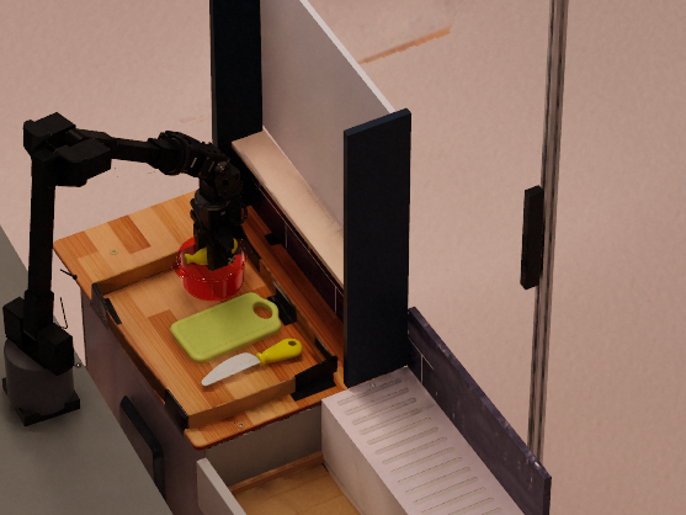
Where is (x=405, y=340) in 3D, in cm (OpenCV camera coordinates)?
(7.8, 10.4, 441.8)

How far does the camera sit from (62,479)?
14.082ft

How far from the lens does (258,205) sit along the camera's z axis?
4.642m

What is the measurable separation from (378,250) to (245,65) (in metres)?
0.350

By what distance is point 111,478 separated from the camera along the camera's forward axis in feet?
14.087

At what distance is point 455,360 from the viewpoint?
169.94 inches

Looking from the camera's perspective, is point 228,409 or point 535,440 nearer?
point 228,409

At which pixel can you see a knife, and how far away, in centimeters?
[218, 373], 442.6 centimeters

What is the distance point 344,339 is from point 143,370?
0.856 ft

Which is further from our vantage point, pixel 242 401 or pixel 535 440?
pixel 535 440

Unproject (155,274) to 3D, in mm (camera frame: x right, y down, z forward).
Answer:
(-241, 21, 4565)

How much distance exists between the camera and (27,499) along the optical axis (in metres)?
4.269

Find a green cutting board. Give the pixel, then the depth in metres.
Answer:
(219, 340), 4.468 metres

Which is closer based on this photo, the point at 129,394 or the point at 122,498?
the point at 122,498

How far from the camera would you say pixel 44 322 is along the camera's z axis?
14.037ft

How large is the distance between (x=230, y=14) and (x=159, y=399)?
48.9 centimetres

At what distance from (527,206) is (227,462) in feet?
1.605

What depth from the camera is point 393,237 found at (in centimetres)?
428.4

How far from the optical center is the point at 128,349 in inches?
175.27
